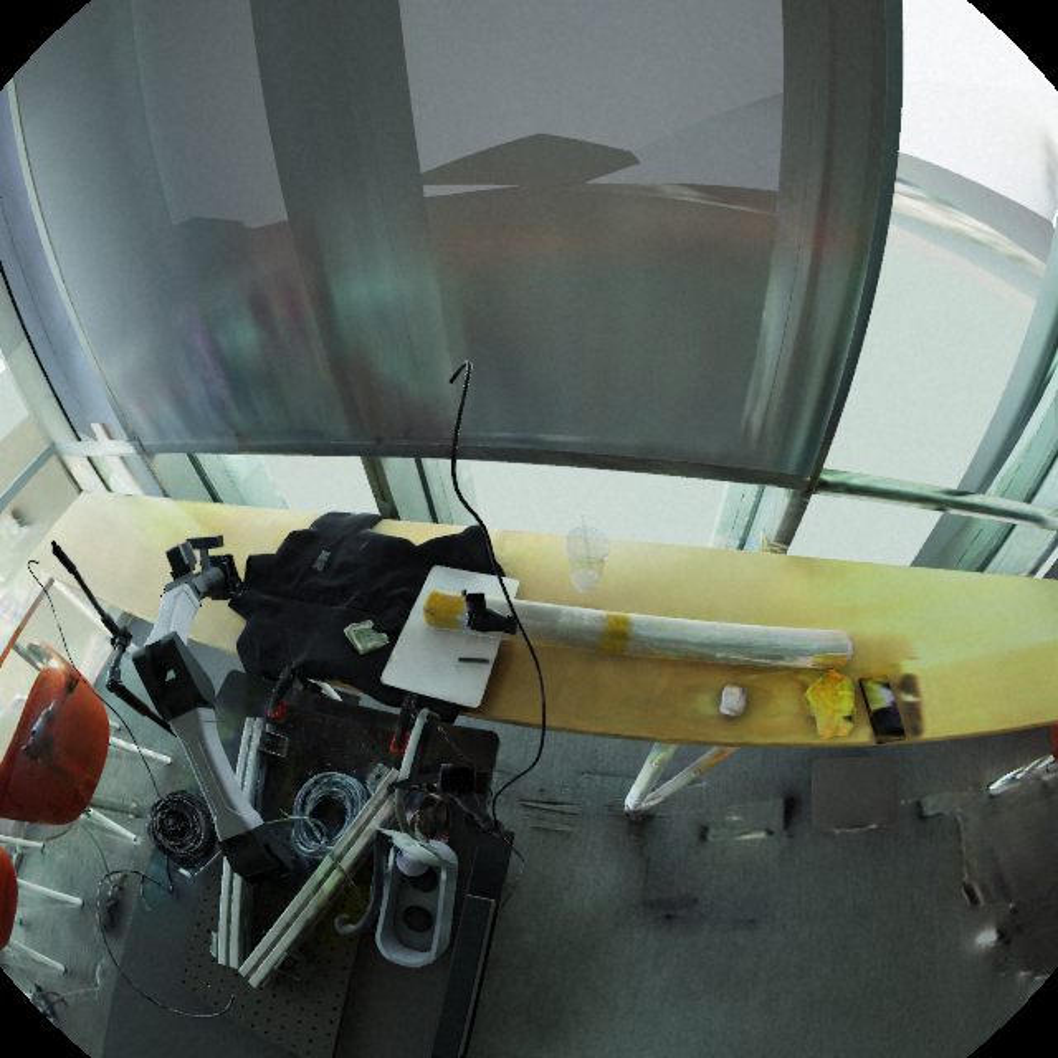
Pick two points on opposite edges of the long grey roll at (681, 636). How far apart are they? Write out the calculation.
True span ≈ 7.3 cm
Opposite edges: (679, 659), (683, 619)
Span in pixels = √((683 − 679)² + (659 − 619)²) = 40 px
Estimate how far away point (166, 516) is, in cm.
128.3
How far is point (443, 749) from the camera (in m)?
0.717
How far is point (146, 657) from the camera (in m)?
0.525
